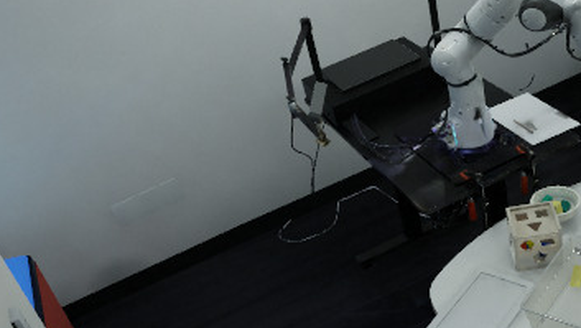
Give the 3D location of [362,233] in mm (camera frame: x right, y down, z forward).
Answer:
(361, 344, 3865)

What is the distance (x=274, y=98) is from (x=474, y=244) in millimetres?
1563

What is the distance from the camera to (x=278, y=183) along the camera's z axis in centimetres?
397.7

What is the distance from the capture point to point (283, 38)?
3.650 metres

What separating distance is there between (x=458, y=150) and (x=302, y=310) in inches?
48.40

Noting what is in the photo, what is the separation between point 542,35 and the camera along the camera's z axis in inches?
165.76

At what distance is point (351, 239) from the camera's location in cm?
384.4

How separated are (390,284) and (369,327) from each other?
0.272 metres

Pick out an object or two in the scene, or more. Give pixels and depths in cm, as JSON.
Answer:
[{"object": "wooden shape sorter box", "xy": [543, 223], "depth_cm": 227.0}, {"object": "white bin lid", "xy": [483, 318], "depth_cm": 218.3}]

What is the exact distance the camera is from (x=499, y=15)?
2253mm

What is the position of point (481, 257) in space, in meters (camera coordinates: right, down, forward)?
(0.597, 0.293, 2.405)

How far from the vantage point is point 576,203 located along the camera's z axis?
2.430 meters

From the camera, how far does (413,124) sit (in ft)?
9.385

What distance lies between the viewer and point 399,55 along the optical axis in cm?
313.5
